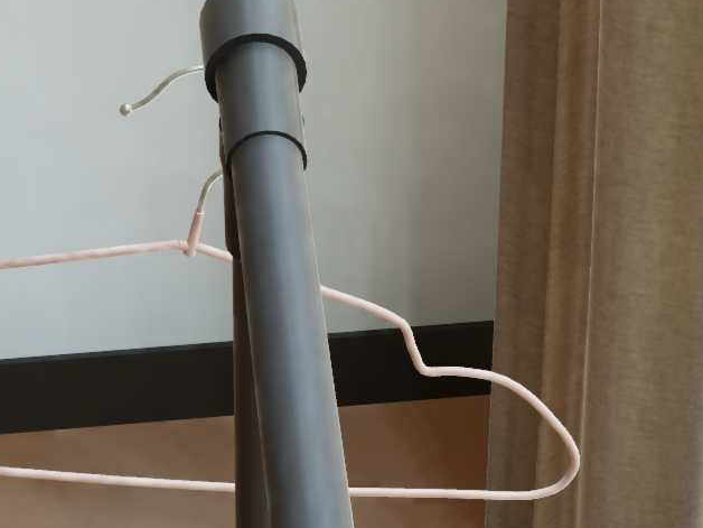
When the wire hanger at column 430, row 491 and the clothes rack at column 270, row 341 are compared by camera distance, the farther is the wire hanger.
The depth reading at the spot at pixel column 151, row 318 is 2.18 meters.
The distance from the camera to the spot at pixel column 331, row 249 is 2.15 meters.
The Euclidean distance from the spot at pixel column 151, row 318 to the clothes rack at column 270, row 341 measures 1.49 meters.
